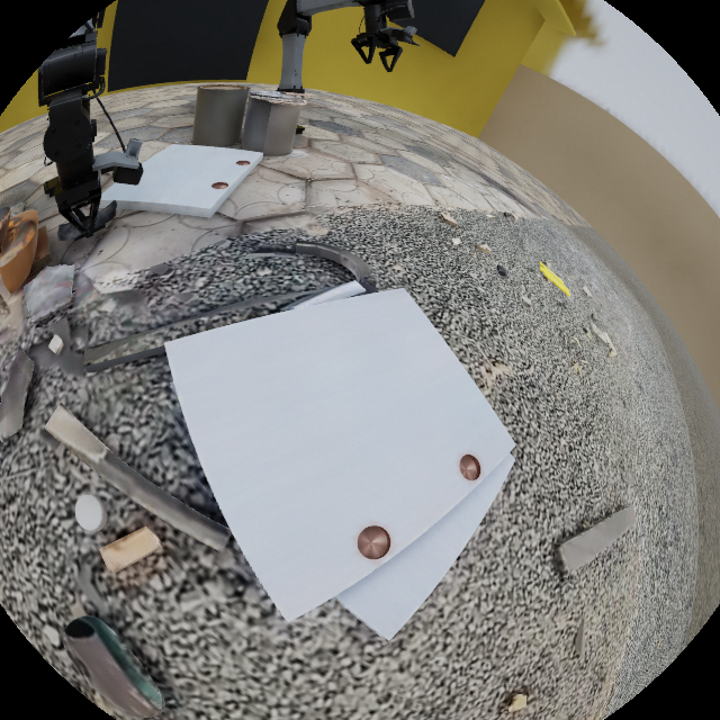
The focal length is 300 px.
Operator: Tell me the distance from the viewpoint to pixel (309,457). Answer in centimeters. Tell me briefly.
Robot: It's roughly 23.0 centimeters from the lens.
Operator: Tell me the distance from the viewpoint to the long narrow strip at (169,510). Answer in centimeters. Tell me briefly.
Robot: It's roughly 17.9 centimeters from the lens.
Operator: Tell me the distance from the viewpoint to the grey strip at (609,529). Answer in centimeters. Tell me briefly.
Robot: It's roughly 30.6 centimeters from the lens.
